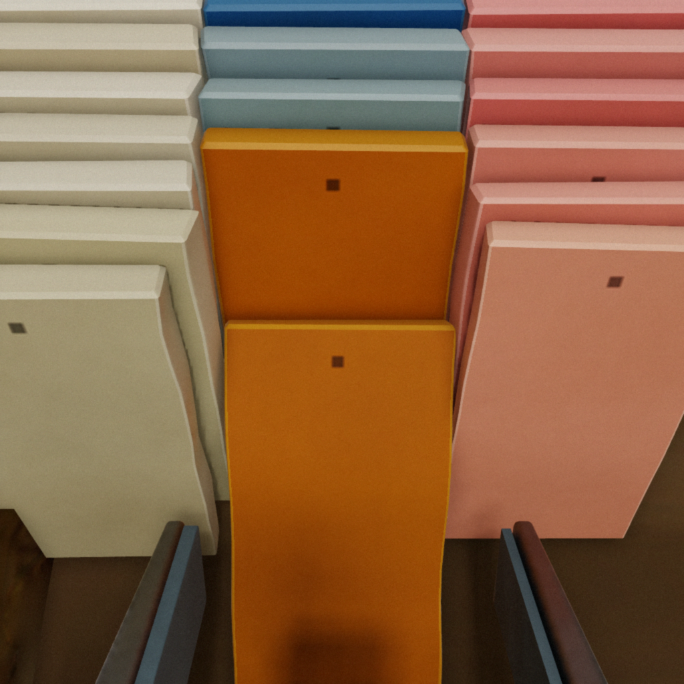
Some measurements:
Please tell me the depth of the pink wax slab @ <563, 95> as seen from the camera. Use a full sentence.
By my estimate, the pink wax slab @ <563, 95> is 13.0 centimeters from the camera.
Is the camera closer to the orange wax slab @ <337, 454> than to the grey blue wax slab @ <225, 99>? Yes or no?
no
Determine whether the point at <25, 671> is located at a distance greater than 29 centimeters from the camera. Yes or no?
no
what's the real distance the orange wax slab @ <337, 454> to the pink wax slab @ <563, 95>
Use a full sentence.
The distance separating the orange wax slab @ <337, 454> and the pink wax slab @ <563, 95> is roughly 8.6 centimeters.
what depth is the point at <102, 275> at
Use a full sentence.
From the viewpoint of this photo, the point at <102, 275> is 11.9 centimeters away.
